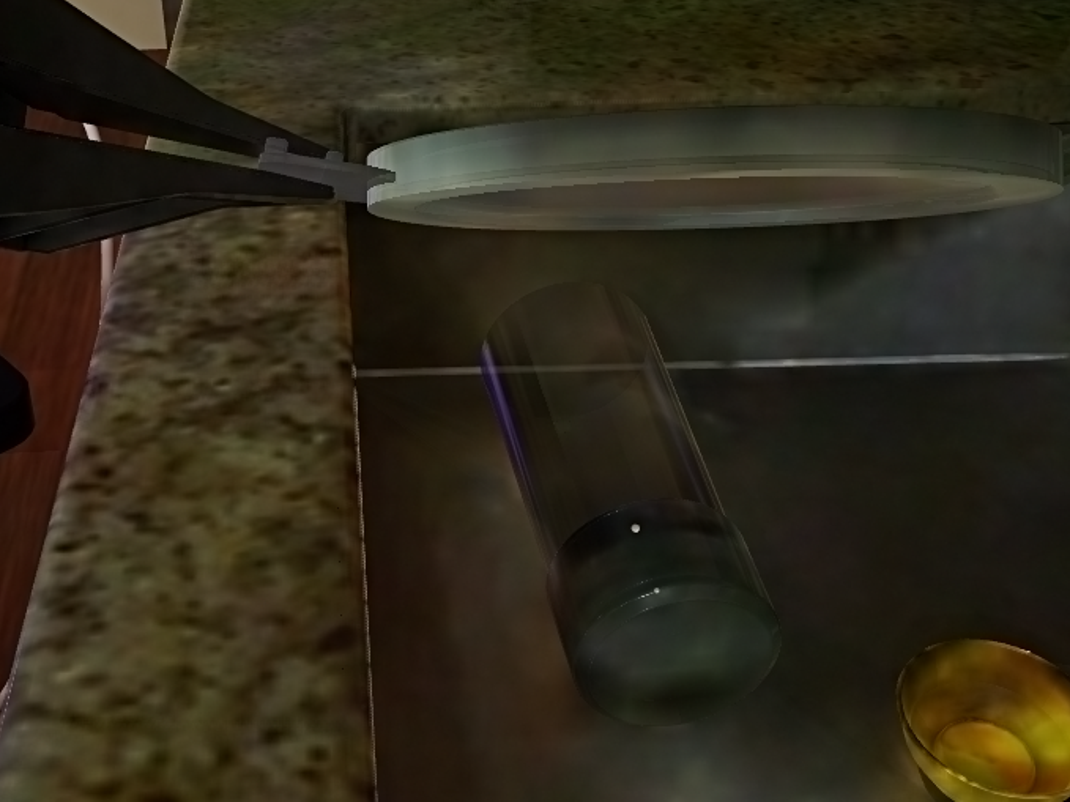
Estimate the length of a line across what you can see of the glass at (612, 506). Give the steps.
True size ≈ 7.2 cm
Edge pixels: (536, 540), (705, 467)
Size in pixels = √((705 − 536)² + (540 − 467)²) = 184 px
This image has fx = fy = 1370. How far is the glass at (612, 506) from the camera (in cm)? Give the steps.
Depth = focal length × true size ÷ size in pixels = 1370 × 7.2 ÷ 184 = 53.6 cm
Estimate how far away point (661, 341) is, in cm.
69.4
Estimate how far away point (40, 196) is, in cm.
27.5
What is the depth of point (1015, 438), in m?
0.652
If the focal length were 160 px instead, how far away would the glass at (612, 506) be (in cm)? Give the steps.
Depth = focal length × true size ÷ size in pixels = 160 × 7.2 ÷ 184 = 6.3 cm
